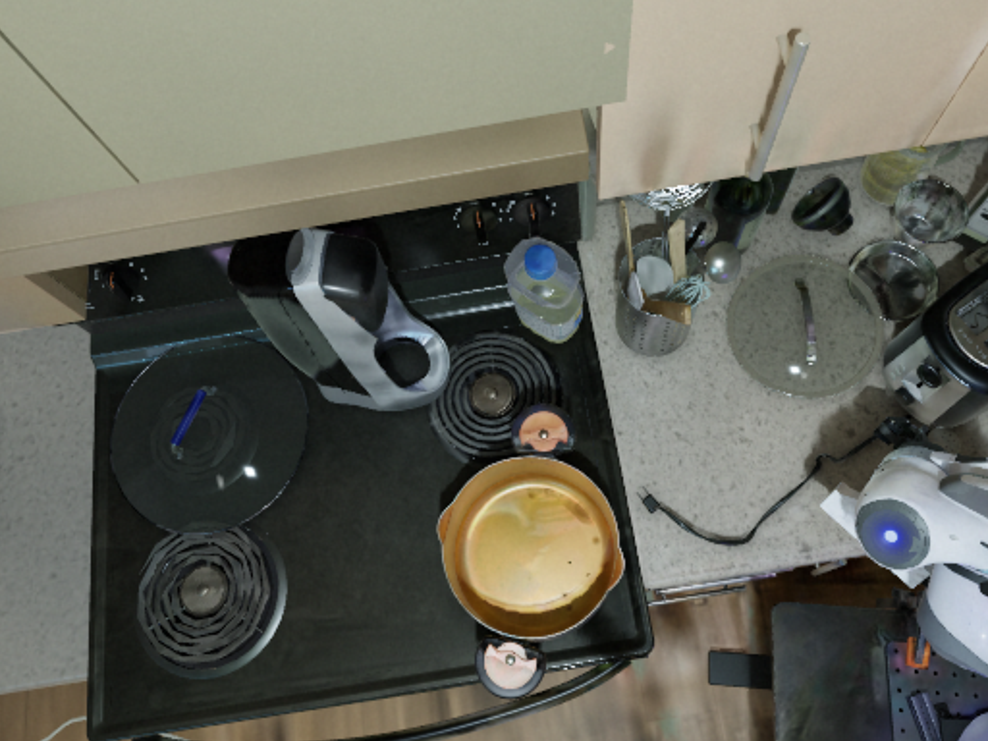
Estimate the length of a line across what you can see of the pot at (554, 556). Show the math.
Actual size ≈ 25.0 cm
Edge pixels: (455, 496), (598, 607)
Size in the image = √((598 − 455)² + (607 − 496)²) = 181 px
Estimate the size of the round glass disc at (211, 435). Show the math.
Actual size ≈ 30.2 cm
Edge pixels: (110, 435), (308, 435)
Size in the image = 308 − 110 = 198 px
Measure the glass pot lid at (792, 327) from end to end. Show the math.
Actual size ≈ 23.1 cm
Edge pixels: (725, 327), (883, 327)
Size in the image = 883 − 725 = 158 px
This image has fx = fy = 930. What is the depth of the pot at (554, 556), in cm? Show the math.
Depth = focal length × actual size ÷ size in the image = 930 × 25.0 ÷ 181 = 128.5 cm
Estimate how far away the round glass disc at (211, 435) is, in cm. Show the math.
Depth = focal length × actual size ÷ size in the image = 930 × 30.2 ÷ 198 = 141.8 cm
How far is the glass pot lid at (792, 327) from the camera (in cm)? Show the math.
Depth = focal length × actual size ÷ size in the image = 930 × 23.1 ÷ 158 = 136.0 cm
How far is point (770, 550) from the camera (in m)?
1.324
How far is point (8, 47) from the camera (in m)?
0.588
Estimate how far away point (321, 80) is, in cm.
66.5
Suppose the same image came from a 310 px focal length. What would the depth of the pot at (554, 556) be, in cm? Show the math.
Depth = focal length × actual size ÷ size in the image = 310 × 25.0 ÷ 181 = 42.8 cm
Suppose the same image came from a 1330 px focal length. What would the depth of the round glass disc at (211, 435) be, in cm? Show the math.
Depth = focal length × actual size ÷ size in the image = 1330 × 30.2 ÷ 198 = 202.9 cm
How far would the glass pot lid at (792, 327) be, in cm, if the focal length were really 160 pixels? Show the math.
Depth = focal length × actual size ÷ size in the image = 160 × 23.1 ÷ 158 = 23.4 cm
